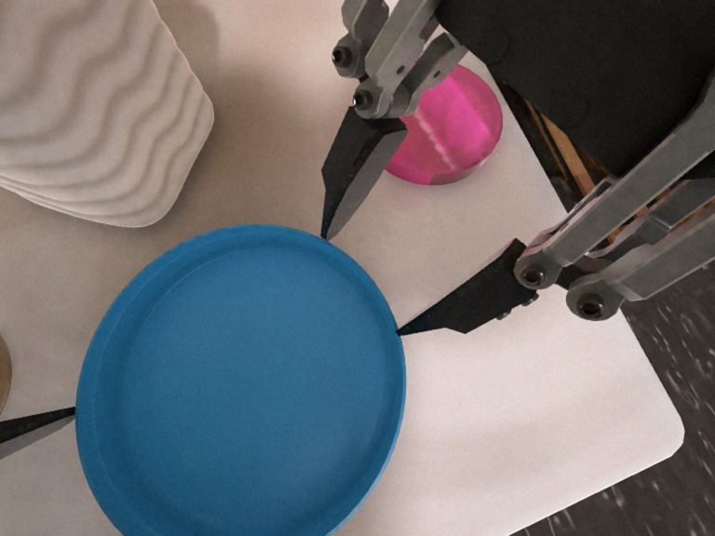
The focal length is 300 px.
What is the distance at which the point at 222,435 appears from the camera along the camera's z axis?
129 mm

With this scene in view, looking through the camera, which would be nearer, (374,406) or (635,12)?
(635,12)

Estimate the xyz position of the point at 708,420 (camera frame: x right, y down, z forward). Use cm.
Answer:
(71.3, 30.9, 60.2)

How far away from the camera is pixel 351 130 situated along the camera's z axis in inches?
3.77

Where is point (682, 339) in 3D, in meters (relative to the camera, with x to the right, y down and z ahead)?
(0.708, 0.155, 0.645)

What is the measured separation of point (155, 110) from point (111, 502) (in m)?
0.18

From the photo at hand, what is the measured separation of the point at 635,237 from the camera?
0.237ft

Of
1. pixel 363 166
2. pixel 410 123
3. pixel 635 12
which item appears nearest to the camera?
pixel 635 12

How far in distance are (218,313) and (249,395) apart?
41 millimetres

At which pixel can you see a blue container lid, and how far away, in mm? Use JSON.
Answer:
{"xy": [200, 418], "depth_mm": 131}

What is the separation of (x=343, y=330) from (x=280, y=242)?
0.06m

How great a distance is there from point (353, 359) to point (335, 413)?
2.4 cm

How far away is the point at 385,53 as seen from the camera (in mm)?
71

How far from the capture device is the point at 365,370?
0.14m

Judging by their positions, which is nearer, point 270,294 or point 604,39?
point 604,39

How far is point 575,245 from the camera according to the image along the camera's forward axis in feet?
0.20

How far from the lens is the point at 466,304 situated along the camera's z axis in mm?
92

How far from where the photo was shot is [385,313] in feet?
0.43
